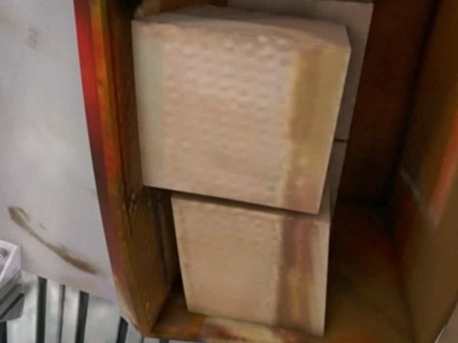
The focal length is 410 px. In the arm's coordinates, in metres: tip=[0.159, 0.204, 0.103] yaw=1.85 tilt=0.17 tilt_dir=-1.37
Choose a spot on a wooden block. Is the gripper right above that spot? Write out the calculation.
Wooden block: pixel (219, 81)
Where the gripper would land: (263, 275)
Offset right in the picture: about -0.014 m
Offset up in the picture: about 0.076 m
Picture right, in the arm's axes = (cos(yaw), sin(yaw)) = (cos(1.85), sin(1.85)) = (-0.276, 0.961)
Picture up, in the arm's axes = (-sin(yaw), cos(yaw)) = (-0.961, -0.276)
Move = offset right * picture right + offset up * picture up = -0.014 * (-0.276, 0.961) + 0.076 * (-0.961, -0.276) = (-0.069, -0.034) m
Target = tip + move = (0.159, 0.204) + (-0.069, -0.034) = (0.090, 0.170) m
Length of the move = sqrt((-0.069)^2 + (-0.034)^2) = 0.077 m
Lined up (within 0.02 m)? 0.077 >= 0.02, so no
